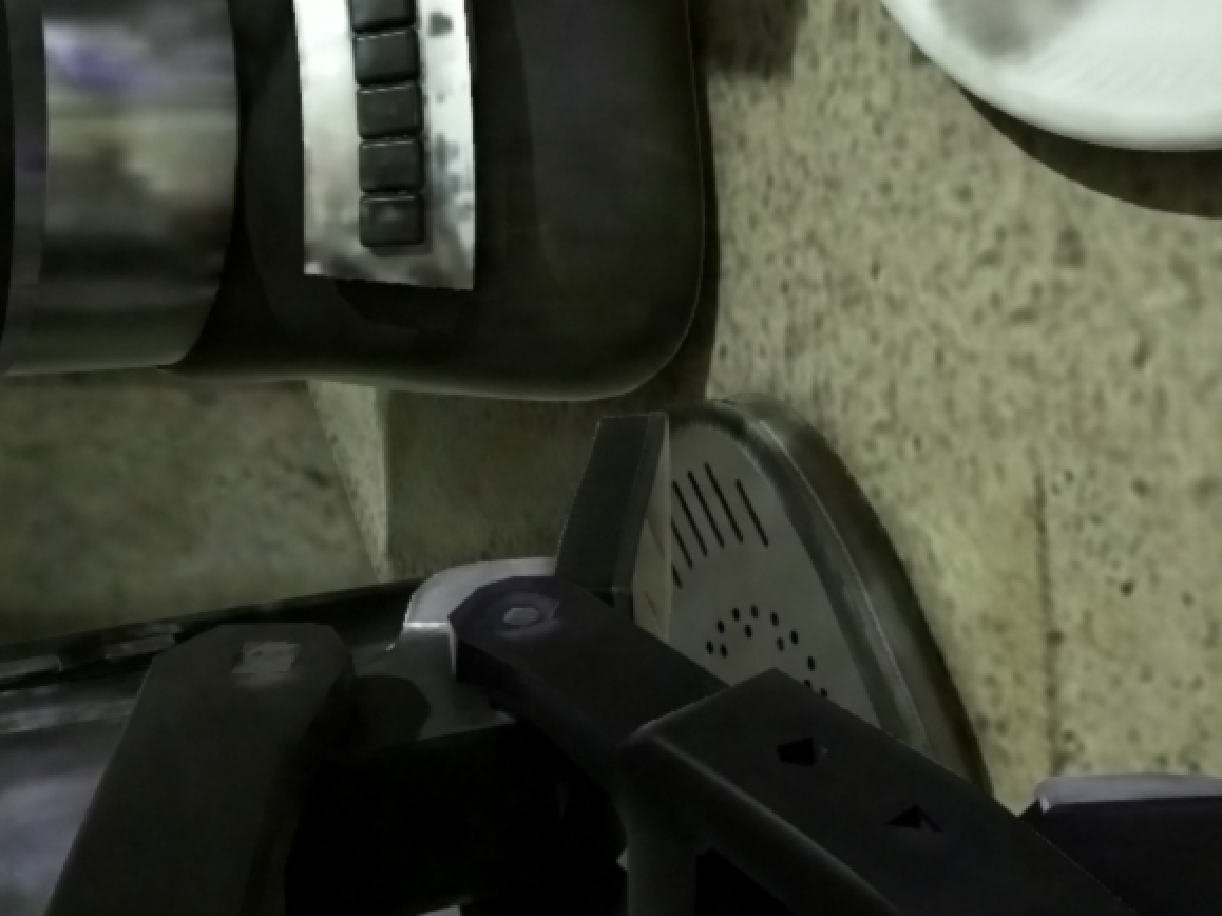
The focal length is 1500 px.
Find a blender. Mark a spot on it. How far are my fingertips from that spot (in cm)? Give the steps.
Where the fingertips would meet: pixel (1058, 442), depth ≈ 17.3 cm
Blender: pixel (490, 121), depth ≈ 37.7 cm
Forward = object depth - fingertip depth = 37.7 - 17.3 = 20.4 cm
Right of the fingertips ≈ -10.9 cm
Down from the fingertips ≈ -7.3 cm
Total distance = √(forward² + right² + down²) = √(20.4² + (-10.9)² + (-7.3)²) = 24.3 cm
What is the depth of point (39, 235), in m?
0.469
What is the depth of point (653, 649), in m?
0.107
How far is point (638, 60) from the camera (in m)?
0.392
